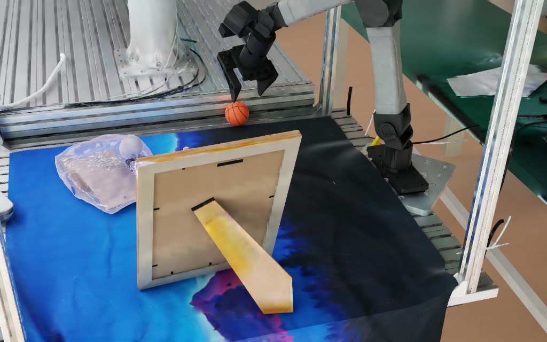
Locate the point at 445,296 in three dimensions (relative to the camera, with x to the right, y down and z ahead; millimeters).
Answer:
(309, 226, 1258)

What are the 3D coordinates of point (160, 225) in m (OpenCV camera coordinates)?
(-0.186, 0.090, 1.150)

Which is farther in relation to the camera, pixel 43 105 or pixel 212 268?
pixel 43 105

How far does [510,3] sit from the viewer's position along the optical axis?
107.66 inches

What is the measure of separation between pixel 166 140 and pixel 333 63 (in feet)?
1.567

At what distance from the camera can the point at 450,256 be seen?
1.378 m

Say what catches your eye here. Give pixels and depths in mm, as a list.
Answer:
- thick white cable (50, 79): 1857 mm
- plastic bag (90, 169): 1552 mm
- small orange basketball (238, 112): 1805 mm

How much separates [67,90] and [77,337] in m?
0.859

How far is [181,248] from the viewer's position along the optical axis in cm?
122.4

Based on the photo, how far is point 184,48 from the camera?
2.019m

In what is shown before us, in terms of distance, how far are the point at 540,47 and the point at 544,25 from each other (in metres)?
0.231

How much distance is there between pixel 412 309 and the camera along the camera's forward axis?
125.2 centimetres

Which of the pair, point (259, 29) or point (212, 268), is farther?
point (259, 29)

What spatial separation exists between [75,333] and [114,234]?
0.925ft

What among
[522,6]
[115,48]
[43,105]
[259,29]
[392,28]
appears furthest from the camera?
[115,48]

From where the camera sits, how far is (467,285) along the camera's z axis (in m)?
1.271

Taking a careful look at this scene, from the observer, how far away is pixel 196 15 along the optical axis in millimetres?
2383

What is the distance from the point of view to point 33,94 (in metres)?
1.773
